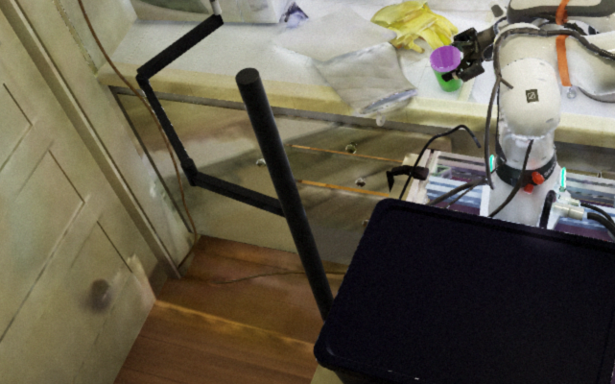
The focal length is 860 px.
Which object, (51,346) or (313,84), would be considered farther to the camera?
(51,346)

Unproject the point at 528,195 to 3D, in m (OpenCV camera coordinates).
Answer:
(0.446, 0.007, 1.727)

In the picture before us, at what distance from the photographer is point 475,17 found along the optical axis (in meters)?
2.300

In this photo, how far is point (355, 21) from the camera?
7.769 ft

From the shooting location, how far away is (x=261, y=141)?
50.24 inches

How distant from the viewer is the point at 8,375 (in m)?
2.426

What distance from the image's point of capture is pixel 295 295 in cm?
298.0

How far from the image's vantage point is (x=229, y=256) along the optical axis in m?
3.144

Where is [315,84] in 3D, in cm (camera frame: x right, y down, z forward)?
(2.0, -28.8, 228.3)

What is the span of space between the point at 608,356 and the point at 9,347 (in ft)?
5.434

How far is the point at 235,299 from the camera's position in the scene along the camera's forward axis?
302.4cm

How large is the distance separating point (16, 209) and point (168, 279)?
0.879 meters

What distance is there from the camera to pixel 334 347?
5.140 feet

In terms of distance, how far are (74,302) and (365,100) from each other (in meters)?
1.162

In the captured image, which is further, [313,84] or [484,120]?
[313,84]

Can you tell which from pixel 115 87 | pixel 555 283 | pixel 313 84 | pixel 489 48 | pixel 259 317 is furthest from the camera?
pixel 259 317

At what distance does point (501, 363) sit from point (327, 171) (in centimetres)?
108.7
